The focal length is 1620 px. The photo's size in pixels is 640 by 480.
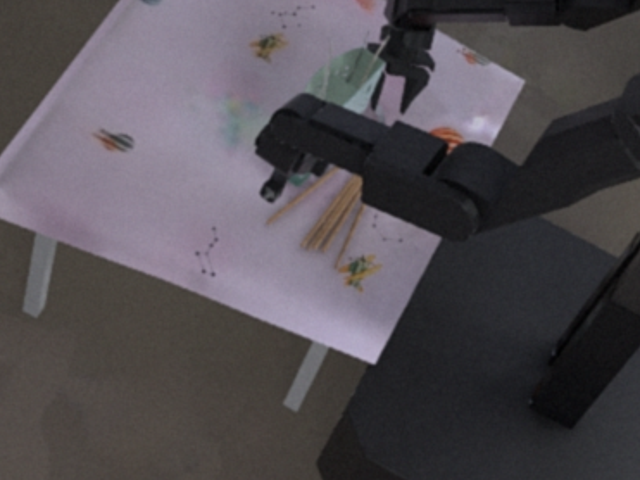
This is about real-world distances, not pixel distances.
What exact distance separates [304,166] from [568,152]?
443 millimetres

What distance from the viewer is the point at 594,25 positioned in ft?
8.029

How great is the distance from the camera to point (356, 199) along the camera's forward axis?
2538mm

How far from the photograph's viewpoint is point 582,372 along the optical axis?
256.1 centimetres

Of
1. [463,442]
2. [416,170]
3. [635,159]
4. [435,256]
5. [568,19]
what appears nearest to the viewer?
[635,159]

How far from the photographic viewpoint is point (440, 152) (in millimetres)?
2163

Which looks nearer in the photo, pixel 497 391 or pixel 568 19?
pixel 568 19

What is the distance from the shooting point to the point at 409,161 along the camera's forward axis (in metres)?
2.131

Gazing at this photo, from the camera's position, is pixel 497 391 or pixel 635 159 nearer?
pixel 635 159

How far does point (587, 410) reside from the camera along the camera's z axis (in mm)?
2628

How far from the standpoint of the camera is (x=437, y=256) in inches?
110.77

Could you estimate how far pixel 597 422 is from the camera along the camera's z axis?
2709 mm

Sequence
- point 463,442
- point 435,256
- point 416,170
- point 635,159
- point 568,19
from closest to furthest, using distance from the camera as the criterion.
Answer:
point 635,159
point 416,170
point 568,19
point 463,442
point 435,256

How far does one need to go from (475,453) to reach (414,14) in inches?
27.90

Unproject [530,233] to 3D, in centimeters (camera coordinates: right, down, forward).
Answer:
(37.3, -1.1, 288.8)

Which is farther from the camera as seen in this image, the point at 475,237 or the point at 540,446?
the point at 475,237

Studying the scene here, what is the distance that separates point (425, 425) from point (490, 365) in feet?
0.569

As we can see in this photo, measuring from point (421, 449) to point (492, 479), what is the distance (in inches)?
4.81

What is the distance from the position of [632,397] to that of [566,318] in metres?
0.175

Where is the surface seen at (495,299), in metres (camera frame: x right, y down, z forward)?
(0.302, 0.102, 2.794)

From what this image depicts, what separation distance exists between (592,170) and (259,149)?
19.93 inches

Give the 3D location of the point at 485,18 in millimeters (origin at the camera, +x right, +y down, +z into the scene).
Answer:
(253, -338, 2475)

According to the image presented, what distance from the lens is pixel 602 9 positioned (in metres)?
2.385
